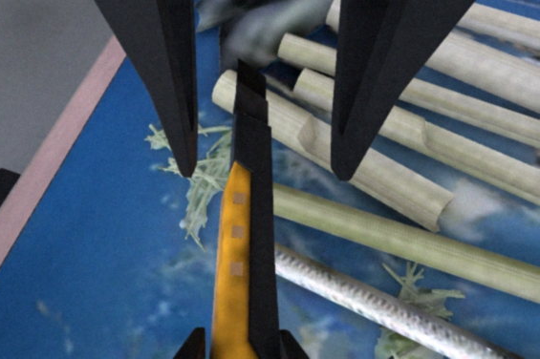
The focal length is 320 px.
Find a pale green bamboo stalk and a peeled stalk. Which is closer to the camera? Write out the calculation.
Pale green bamboo stalk: pixel (507, 274), depth ≈ 18.9 cm
Peeled stalk: pixel (404, 184), depth ≈ 22.7 cm
Depths: 18.9 < 22.7
Closer to the camera: pale green bamboo stalk
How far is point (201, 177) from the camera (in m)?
0.235
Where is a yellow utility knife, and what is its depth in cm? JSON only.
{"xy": [249, 205], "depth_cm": 11.3}
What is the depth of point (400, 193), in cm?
22.6
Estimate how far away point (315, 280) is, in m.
0.189
